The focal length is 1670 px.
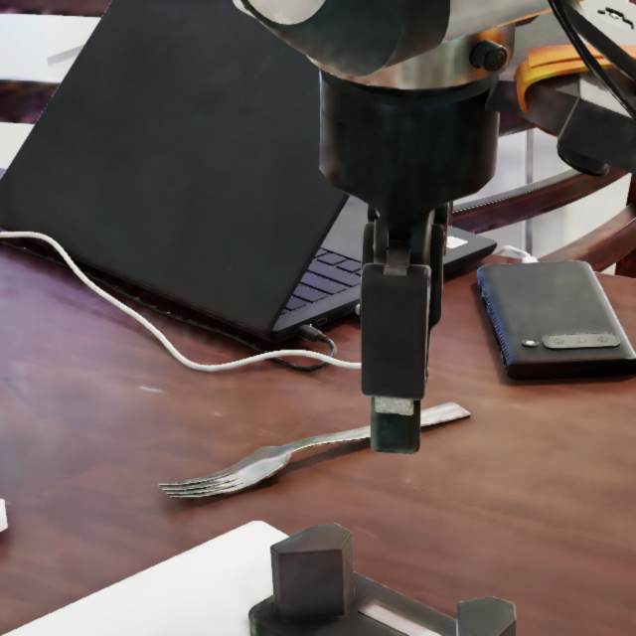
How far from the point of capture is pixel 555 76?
0.651 m

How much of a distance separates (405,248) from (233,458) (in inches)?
11.32

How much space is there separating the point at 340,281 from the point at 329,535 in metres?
0.404

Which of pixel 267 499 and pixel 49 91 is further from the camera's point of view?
pixel 49 91

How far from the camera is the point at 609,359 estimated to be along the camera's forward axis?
3.361 feet

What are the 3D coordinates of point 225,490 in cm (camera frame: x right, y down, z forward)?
(-5.0, 9.3, 90.5)

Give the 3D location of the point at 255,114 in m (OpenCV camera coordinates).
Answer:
(-0.043, -0.141, 1.159)

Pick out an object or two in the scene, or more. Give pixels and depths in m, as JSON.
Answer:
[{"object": "white cable", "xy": [191, 364], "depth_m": 1.055}, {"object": "metal utensil", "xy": [246, 470], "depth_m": 0.923}, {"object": "black rectangular slab", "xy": [561, 303], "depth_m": 1.104}]

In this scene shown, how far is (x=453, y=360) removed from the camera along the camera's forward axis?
1.059 metres

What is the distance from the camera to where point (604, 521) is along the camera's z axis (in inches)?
34.35

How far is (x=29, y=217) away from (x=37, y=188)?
25 millimetres

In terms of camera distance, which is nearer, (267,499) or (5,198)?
(267,499)

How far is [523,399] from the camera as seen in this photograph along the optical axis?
1005 mm

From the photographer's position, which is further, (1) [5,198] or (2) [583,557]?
(1) [5,198]

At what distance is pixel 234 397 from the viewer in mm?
1016

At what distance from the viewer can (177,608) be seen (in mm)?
793

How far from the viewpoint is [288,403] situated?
1.007m

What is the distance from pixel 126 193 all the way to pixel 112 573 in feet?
1.382
